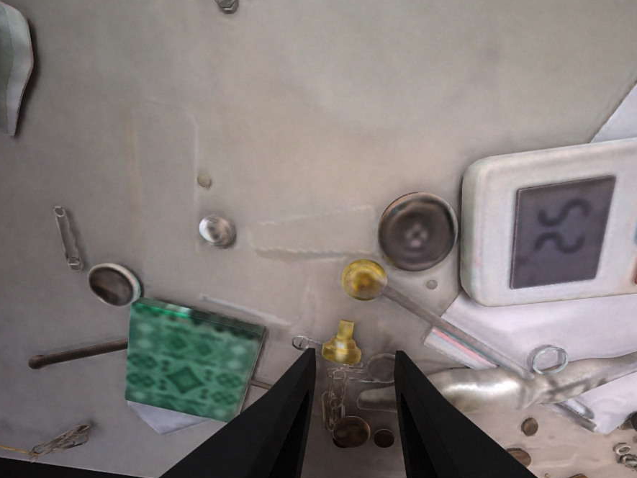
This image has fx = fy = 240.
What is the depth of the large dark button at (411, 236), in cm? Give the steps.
True size ≈ 3.2 cm
Edges: (387, 261), (446, 202)
Size in the image = √((446 − 387)² + (261 − 202)²) = 83 px
Depth = focal length × true size / size in the image = 240 × 3.2 / 83 = 9.3 cm
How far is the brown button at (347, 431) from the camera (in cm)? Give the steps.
True size ≈ 2.0 cm
Edges: (332, 431), (369, 431)
Size in the image = 369 − 332 = 37 px
Depth = focal length × true size / size in the image = 240 × 2.0 / 37 = 13.0 cm
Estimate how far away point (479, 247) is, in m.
0.085
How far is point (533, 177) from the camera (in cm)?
7.6
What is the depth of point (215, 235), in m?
0.096
